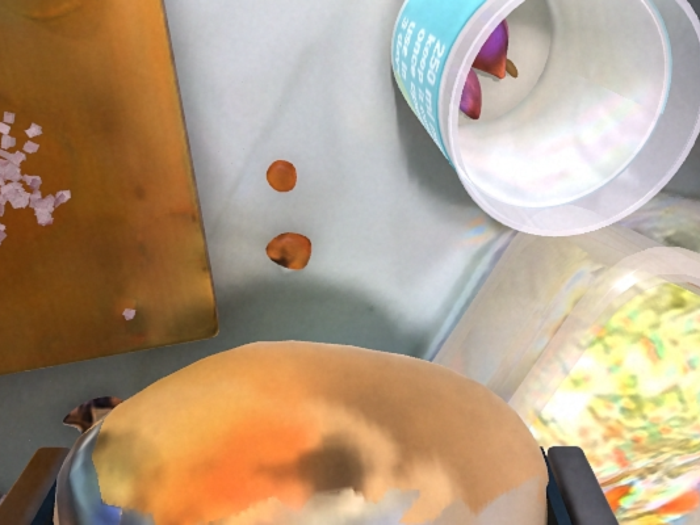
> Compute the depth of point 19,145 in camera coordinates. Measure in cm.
23.1 cm, roughly.
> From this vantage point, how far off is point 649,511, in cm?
Around 30.2 cm.
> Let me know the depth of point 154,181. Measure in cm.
Its depth is about 24.4 cm.
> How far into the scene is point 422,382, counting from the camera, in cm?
11.5 cm from the camera.
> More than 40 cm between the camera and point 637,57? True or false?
False.
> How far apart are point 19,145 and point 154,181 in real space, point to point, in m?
Close to 0.042 m.
